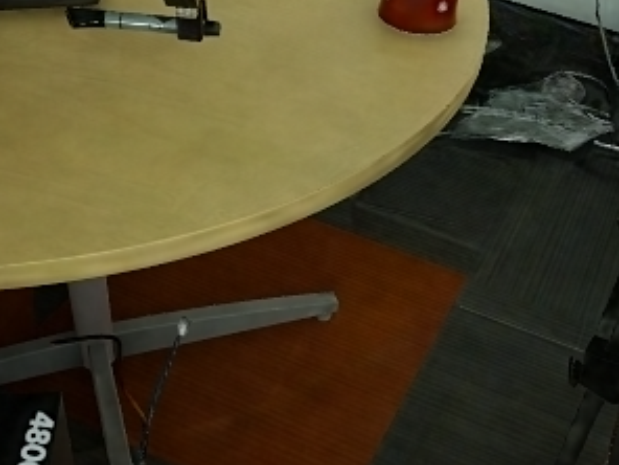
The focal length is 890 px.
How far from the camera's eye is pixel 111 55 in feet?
2.90

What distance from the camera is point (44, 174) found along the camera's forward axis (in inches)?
29.22

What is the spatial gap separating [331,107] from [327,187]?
0.12 meters

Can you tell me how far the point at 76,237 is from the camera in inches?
27.12

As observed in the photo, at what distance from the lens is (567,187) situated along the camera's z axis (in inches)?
77.12

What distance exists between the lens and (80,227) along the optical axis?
0.70 m

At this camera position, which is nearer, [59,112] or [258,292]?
[59,112]

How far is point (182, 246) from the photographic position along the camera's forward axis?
2.306ft

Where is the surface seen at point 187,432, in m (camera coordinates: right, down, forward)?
(-0.187, 0.310, 1.432)

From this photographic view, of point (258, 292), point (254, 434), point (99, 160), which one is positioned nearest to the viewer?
point (99, 160)

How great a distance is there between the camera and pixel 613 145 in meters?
2.08

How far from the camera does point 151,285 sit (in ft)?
5.47

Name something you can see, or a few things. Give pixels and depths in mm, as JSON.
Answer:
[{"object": "marker", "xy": [166, 26], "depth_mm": 783}]

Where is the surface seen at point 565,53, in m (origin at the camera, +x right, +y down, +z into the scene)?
(0.722, -0.505, 2.426)

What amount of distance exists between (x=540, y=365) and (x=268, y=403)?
485 millimetres

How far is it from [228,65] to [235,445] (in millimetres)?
727

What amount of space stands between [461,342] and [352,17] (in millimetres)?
792

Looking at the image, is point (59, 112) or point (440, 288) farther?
point (440, 288)
